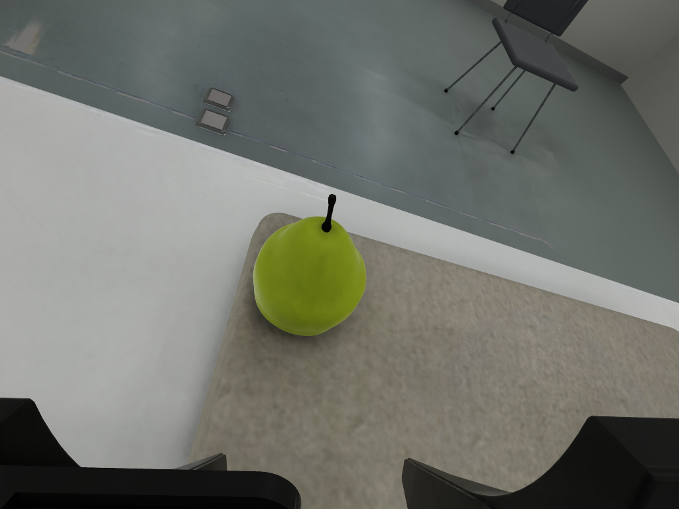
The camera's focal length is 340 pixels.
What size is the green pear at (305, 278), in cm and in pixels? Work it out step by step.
Physical size ≈ 6.9 cm
Edges: (259, 310), (354, 245)
Size in pixels = √((354 - 259)² + (310 - 245)²) = 115 px
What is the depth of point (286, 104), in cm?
161.2
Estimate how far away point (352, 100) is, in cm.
182.7
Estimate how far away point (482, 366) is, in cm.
27.0
